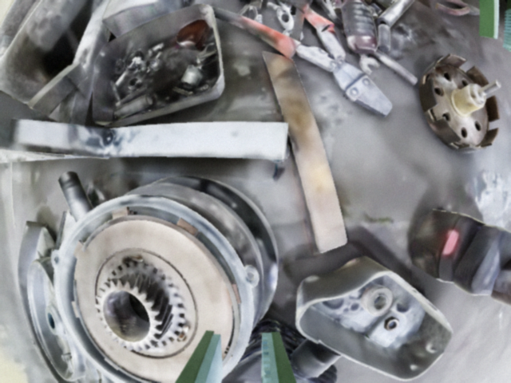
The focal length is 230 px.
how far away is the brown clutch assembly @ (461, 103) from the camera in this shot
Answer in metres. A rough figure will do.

The camera is 0.19 metres from the brown clutch assembly @ (461, 103).

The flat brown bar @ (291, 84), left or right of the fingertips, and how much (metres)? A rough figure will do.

It comes to 0.04 metres right.

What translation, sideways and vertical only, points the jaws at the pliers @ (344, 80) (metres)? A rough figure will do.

Shift 0.10 metres right and 0.21 metres up.

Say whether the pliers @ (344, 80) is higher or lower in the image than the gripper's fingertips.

The pliers @ (344, 80) is higher in the image.

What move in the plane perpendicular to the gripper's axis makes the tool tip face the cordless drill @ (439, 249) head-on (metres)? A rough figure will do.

Correction is 0.18 metres right and 0.03 metres up.

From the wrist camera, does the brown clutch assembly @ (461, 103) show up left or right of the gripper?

My answer: right.

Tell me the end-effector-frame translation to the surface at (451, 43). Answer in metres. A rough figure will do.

Head 0.30 metres right, 0.31 metres up and 0.09 metres forward.

